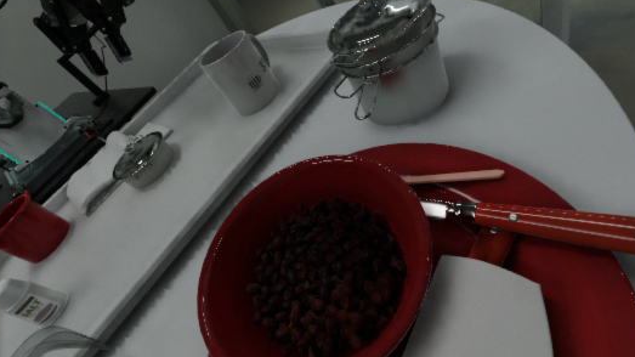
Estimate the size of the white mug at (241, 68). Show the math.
True span: about 12.4 cm
Endpoints: (219, 41), (269, 104)
Span in the image = sqrt((269 - 219)^2 + (104 - 41)^2) = 80 px
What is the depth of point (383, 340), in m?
0.153
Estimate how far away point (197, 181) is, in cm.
43.8
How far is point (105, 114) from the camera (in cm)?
93.8
